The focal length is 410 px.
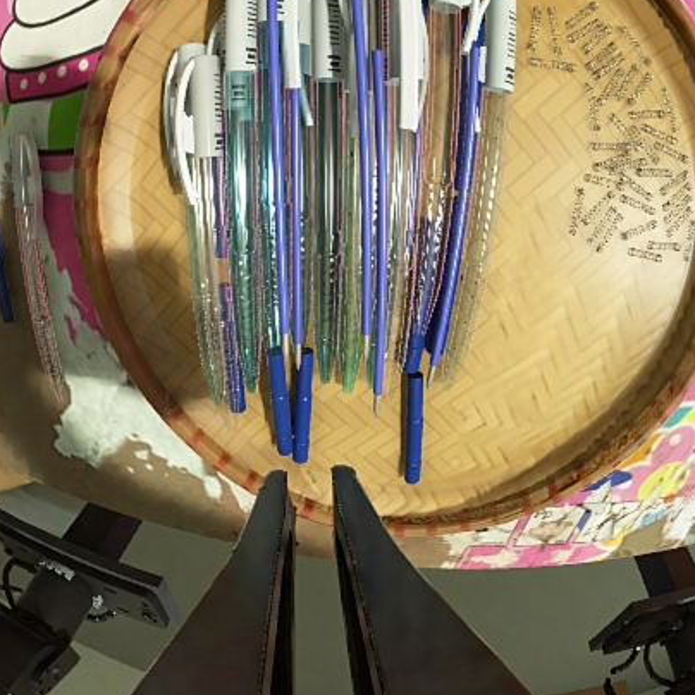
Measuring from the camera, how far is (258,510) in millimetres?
78

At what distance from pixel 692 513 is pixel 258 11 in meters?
0.36

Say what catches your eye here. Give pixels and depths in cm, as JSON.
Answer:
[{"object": "blue ink cartridge", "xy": [377, 62], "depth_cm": 9.4}, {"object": "clear pen barrel", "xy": [298, 78], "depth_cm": 10.3}]

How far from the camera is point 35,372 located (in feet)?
0.61

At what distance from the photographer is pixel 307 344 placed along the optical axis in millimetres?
158

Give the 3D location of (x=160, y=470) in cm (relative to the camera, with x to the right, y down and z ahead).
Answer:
(-10.3, 7.1, 20.7)

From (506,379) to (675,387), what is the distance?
8.2cm

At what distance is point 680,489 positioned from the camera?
0.19 meters

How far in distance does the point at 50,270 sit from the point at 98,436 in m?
0.10

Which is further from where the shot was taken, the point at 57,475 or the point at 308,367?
the point at 57,475

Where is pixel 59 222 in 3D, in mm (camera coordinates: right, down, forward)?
(-127, -54, 144)

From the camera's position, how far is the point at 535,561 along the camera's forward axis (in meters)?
0.22

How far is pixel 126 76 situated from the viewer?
106 mm

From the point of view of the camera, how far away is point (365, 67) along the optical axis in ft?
0.31

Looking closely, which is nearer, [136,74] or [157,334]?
[136,74]

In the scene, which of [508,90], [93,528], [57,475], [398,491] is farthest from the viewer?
[93,528]

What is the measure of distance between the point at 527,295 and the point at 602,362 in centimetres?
5.0

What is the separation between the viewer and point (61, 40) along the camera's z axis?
0.10 meters
